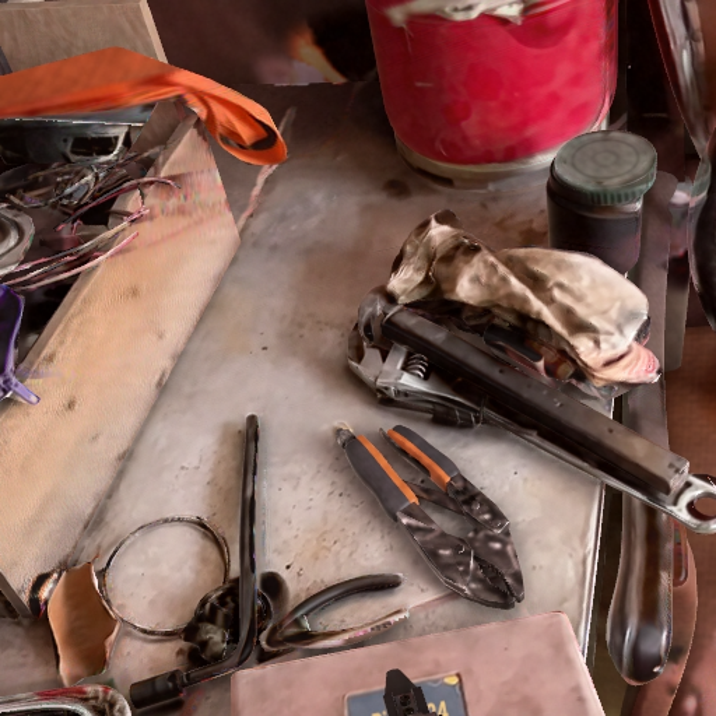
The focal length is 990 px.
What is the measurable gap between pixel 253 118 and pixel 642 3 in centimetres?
40.6

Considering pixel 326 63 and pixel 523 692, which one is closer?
pixel 523 692

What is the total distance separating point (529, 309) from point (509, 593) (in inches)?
9.69

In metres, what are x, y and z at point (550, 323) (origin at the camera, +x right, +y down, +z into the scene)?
(0.160, -0.029, 0.827)

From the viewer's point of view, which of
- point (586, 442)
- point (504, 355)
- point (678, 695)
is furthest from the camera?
point (678, 695)

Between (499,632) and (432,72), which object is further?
(432,72)

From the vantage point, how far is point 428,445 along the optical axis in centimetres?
82.2

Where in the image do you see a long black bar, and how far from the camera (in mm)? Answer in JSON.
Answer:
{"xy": [502, 376], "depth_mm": 841}

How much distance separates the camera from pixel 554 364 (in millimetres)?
838

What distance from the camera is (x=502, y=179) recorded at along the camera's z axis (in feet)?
3.50

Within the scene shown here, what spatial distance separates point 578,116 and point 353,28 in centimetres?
39.3

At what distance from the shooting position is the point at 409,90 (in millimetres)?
1016

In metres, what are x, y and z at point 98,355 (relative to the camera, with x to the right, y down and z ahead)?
(-0.220, -0.002, 0.842)

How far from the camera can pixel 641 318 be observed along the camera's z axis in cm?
84.3

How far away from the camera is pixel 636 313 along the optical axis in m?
0.84

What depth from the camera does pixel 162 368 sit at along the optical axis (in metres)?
0.95

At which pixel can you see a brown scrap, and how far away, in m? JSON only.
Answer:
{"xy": [74, 610], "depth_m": 0.773}

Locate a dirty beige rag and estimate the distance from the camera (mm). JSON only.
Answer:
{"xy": [564, 291], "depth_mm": 854}

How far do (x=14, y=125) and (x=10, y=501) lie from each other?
0.34m

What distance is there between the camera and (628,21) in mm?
1010
